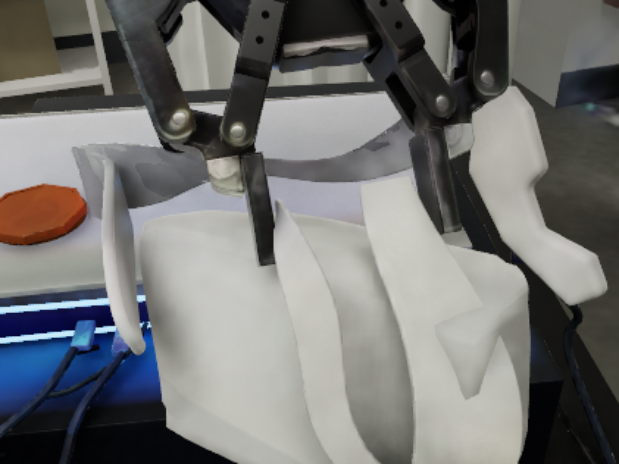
(1) Check if the point at column 434, row 366 is closer to camera than the orange octagonal lid at column 53, row 201. True or false?
Solution: True.
(2) Of the two, the white rounded casing at column 271, row 386 and the point at column 97, row 226, which is closest to the camera? Tell me briefly.
Solution: The white rounded casing at column 271, row 386.
(3) Let me check the distance from the point at column 162, row 188 to the orange octagonal lid at column 53, row 201. Answer in a sentence.
Solution: It's about 19.6 cm.
(4) how much behind the point at column 30, row 436 is the point at column 191, row 30
Answer in a sentence.
Solution: The point at column 191, row 30 is 132.1 cm farther back.
